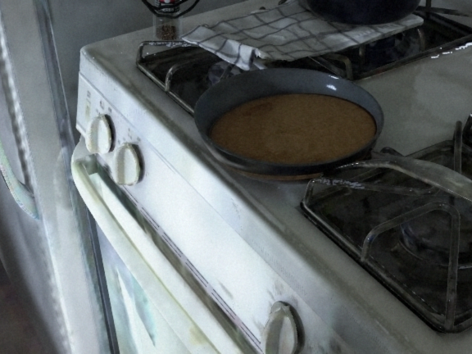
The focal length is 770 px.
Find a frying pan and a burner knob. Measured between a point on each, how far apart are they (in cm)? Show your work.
Frying pan: pixel (272, 80), depth: about 92.0 cm
Burner knob: pixel (125, 156), depth: about 95.1 cm
Offset across the image: about 20.2 cm
Depth offset = 95.1 - 92.0 = 3.1 cm
Total distance = sqrt(offset across the image^2 + depth offset^2) = sqrt(20.2^2 + 3.1^2) = 20.4 cm
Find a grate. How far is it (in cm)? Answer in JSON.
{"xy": [361, 57], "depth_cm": 98.7}
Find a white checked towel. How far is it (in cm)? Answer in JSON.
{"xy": [251, 31], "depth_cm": 102.4}
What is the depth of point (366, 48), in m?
1.096
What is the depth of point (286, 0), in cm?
112.0
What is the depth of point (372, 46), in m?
1.091
